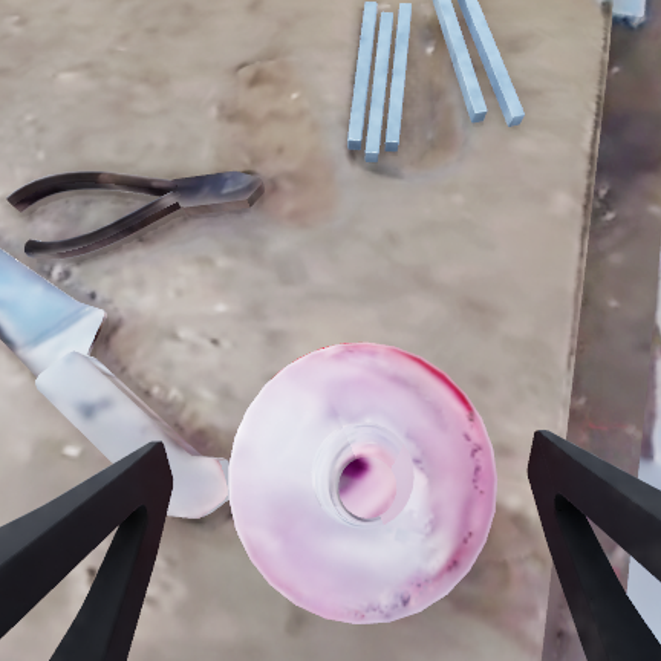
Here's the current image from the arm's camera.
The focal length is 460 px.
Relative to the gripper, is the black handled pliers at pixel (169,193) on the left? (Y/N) Y
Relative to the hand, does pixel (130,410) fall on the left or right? left
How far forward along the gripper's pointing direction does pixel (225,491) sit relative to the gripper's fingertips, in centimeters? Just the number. 8.3
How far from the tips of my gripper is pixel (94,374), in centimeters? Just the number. 19.3
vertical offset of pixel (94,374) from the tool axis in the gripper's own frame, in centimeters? 5.6 down
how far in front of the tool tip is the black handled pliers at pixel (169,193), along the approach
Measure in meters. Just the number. 0.205
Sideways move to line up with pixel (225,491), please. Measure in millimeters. 61 left
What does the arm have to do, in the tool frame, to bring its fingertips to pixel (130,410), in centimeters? 11.4 left, 7.1 down and 11.1 forward
